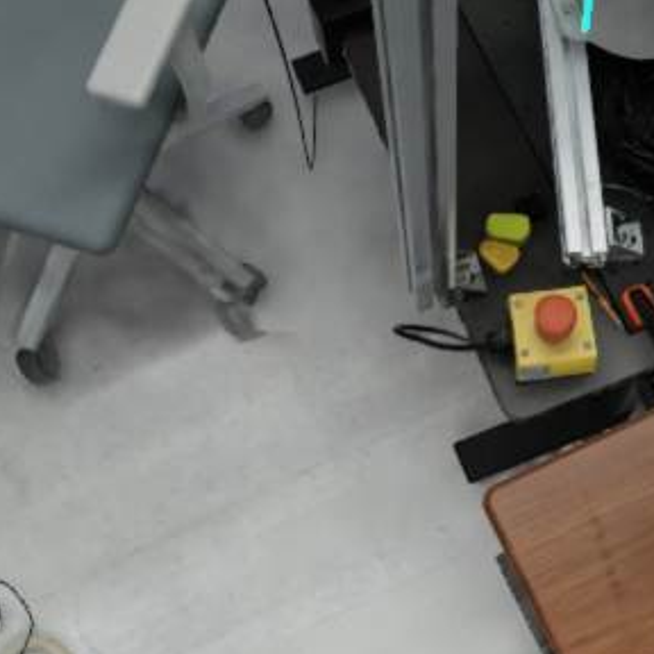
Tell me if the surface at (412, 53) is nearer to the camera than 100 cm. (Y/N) Y.
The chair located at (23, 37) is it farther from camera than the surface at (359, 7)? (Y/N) Y.
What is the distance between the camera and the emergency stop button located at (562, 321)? Approximately 85.1 cm.
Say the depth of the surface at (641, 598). Approximately 82.0 cm.
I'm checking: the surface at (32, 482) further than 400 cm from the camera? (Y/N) N.
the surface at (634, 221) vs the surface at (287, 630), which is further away The surface at (287, 630).
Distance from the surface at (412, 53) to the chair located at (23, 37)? Approximately 98.4 cm.
